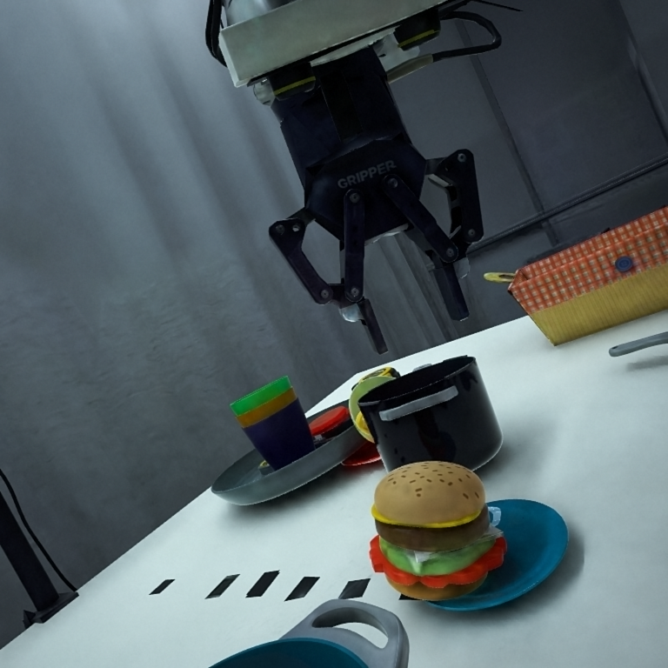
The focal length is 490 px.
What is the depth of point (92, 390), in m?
1.082
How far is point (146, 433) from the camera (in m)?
1.148
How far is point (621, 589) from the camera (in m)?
0.233
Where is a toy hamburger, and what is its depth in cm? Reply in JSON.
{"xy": [451, 544], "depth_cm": 25.8}
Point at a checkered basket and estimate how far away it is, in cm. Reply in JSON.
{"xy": [596, 288], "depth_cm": 60.2}
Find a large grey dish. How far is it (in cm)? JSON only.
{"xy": [245, 481], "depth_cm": 66.9}
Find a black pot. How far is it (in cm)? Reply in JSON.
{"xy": [457, 433], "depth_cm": 38.7}
